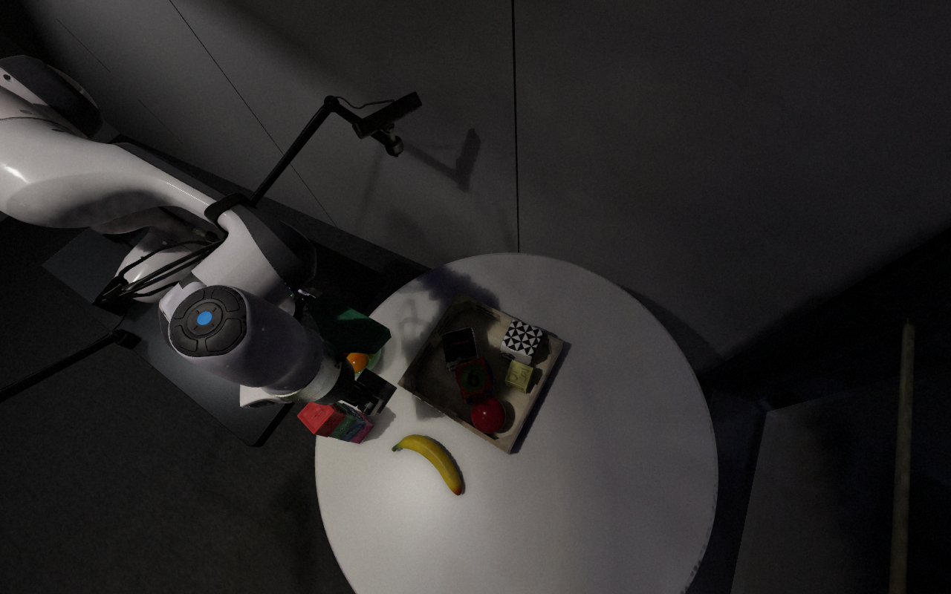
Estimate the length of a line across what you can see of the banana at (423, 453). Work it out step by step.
True size: about 15.5 cm
Edges: (402, 438), (459, 478)
Size in pixels = sqrt((459 - 402)^2 + (478 - 438)^2) = 70 px
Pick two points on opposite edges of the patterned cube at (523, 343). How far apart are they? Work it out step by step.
True size: about 8.7 cm
Edges: (504, 335), (538, 350)
Size in pixels = sqrt((538 - 504)^2 + (350 - 335)^2) = 37 px
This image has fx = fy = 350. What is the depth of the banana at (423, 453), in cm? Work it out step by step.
Distance from the camera = focal length * true size / size in pixels = 350 * 15.5 / 70 = 77.5 cm
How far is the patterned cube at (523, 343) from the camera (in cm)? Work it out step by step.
Distance from the camera = focal length * true size / size in pixels = 350 * 8.7 / 37 = 82.3 cm
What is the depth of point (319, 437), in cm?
84.5
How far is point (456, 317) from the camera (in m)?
0.946
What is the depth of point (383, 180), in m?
1.695
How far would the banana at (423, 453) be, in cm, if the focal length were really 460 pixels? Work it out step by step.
Distance from the camera = focal length * true size / size in pixels = 460 * 15.5 / 70 = 101.9 cm
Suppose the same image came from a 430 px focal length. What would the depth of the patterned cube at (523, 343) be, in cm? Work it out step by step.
Distance from the camera = focal length * true size / size in pixels = 430 * 8.7 / 37 = 101.1 cm
